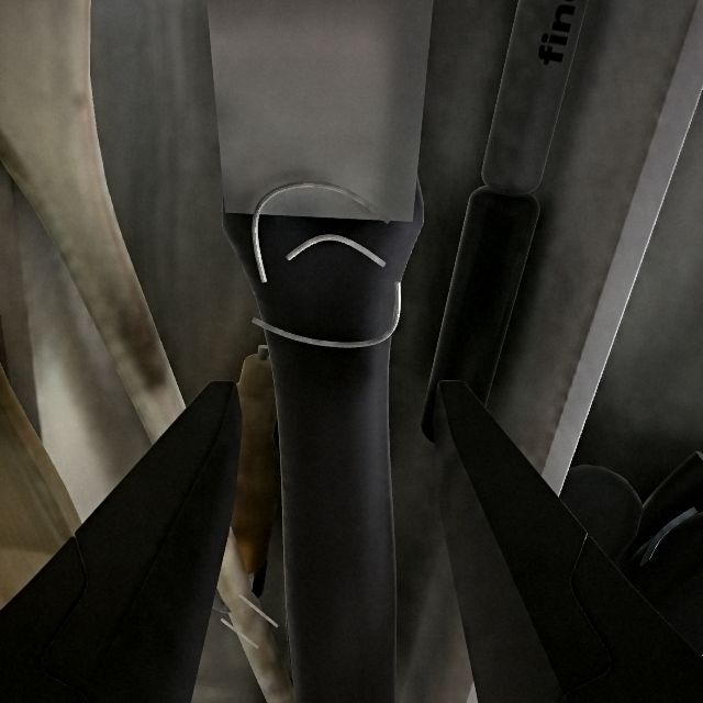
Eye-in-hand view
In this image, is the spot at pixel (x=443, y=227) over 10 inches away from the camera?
no
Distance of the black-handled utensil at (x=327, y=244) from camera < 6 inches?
yes
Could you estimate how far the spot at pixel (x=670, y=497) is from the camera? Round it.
About 6 inches.
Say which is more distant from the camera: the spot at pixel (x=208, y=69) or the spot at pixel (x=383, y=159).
The spot at pixel (x=208, y=69), by depth.
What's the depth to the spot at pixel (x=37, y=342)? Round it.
It's 4 inches away.
